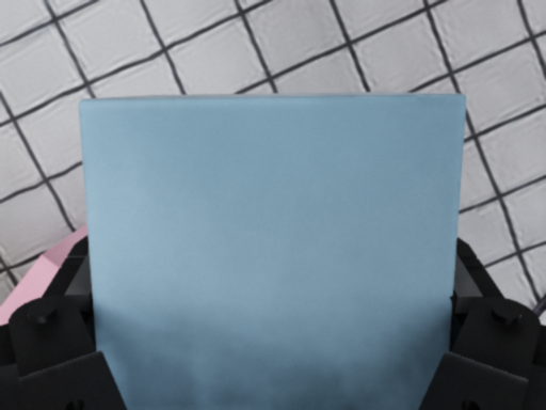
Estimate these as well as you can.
I need to know: is point <13, 268> nearer the camera than point <158, 358> is? Answer: no
Depth comparison between point <446, 79> and point <287, 214>: which is farther? Tell me briefly. Answer: That's point <446, 79>.
i need the depth for point <2, 227>
Tell me briefly. Answer: 12.6 inches from the camera.
Tell me the distance from the camera to point <154, 221>. Tell me briefly. Answer: About 4.0 inches from the camera.
Point <529, 135> to point <287, 214>, how far? Tell me briefly. Answer: Around 10.1 inches, point to point.
From the camera, how far is point <529, 135>? Tell me briefly. Answer: Roughly 12.2 inches.
